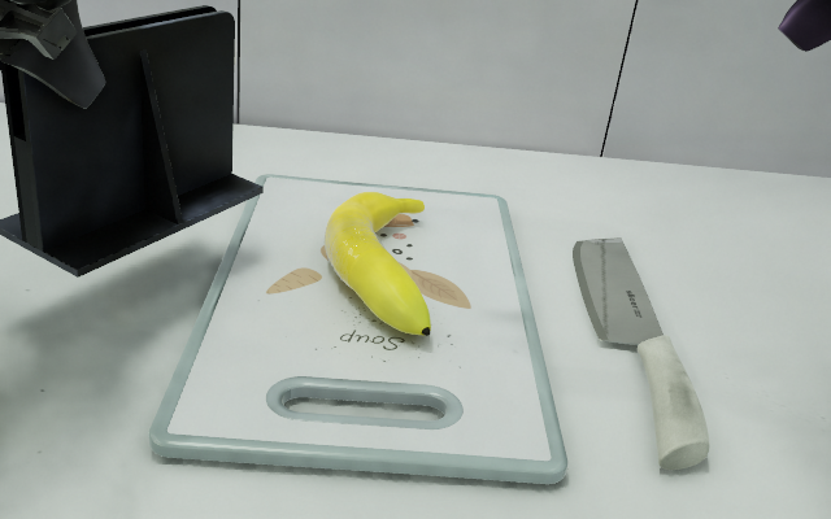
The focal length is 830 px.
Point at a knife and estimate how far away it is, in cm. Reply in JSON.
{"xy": [610, 297], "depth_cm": 62.7}
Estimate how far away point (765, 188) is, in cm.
87.8
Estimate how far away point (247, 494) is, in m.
0.421
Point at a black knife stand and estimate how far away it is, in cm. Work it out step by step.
Pixel: (151, 135)
Opposite edges: (98, 24), (139, 248)
Apparent size = √((139 - 98)² + (248 - 24)²) = 228 px
Real size ≈ 13.3 cm
Distance from the camera = focal length × real size / apparent size = 830 × 13.3 / 228 = 48.4 cm
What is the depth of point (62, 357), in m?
0.505
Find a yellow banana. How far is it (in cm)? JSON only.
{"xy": [352, 245], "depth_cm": 56.8}
